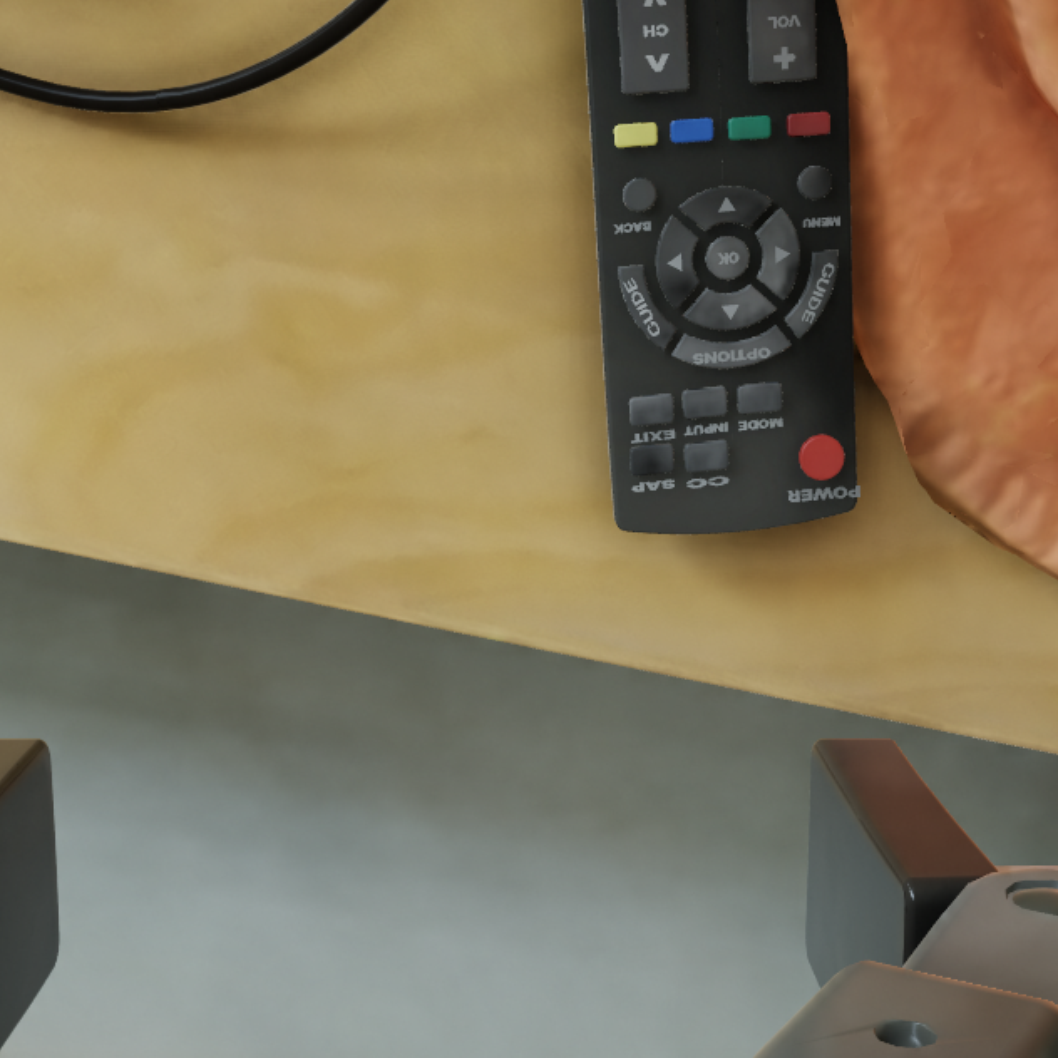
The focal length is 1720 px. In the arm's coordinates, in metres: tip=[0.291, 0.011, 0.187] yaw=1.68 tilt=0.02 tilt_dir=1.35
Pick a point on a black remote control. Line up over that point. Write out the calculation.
Black remote control: at (665, 84)
Going straight down, the gripper lands at: (458, 472)
Error right in the image ≈ 0.038 m
Error up in the image ≈ 0.075 m
Image right, in the arm's axes = (cos(yaw), sin(yaw)) = (cos(1.68), sin(1.68)) = (-0.109, 0.994)
Image up, in the arm's axes = (-sin(yaw), cos(yaw)) = (-0.994, -0.109)
Move = error right * image right + error up * image up = 0.038 * (-0.109, 0.994) + 0.075 * (-0.994, -0.109) = (-0.079, 0.030) m
Target = tip + move = (0.291, 0.011) + (-0.079, 0.030) = (0.212, 0.041) m
Distance to move = sqrt((-0.079)^2 + 0.030^2) = 0.085 m
Lined up before the move (within 0.02 m)? 0.085 >= 0.02, so no
